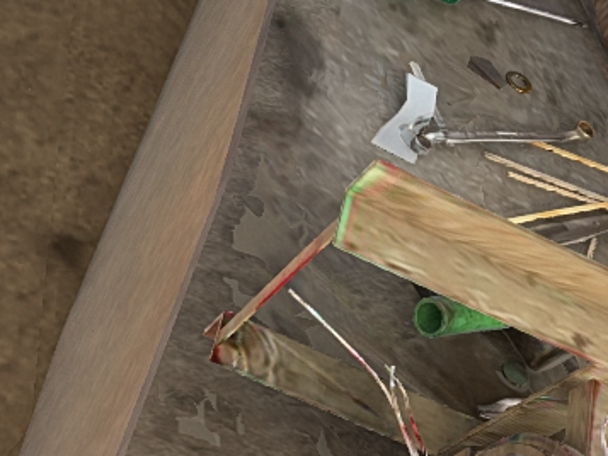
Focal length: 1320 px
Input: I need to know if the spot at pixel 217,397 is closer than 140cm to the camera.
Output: Yes
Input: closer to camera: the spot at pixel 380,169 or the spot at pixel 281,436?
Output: The spot at pixel 380,169
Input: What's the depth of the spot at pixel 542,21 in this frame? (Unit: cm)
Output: 133.7cm
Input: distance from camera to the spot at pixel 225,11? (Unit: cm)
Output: 177.3cm
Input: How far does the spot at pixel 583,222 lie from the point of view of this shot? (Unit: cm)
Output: 112.7cm
